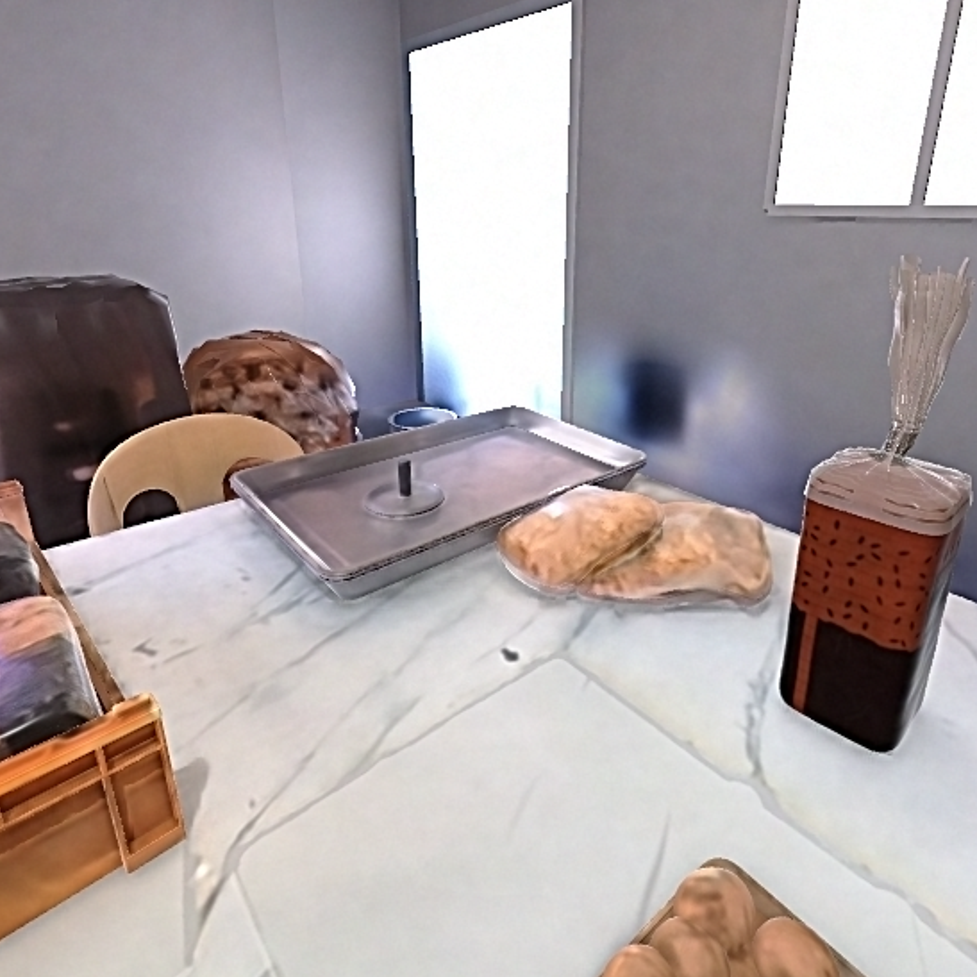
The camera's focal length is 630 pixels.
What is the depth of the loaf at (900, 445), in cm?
53.9
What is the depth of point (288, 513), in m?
0.922
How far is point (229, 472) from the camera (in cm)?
178.2
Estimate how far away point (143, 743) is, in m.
0.439
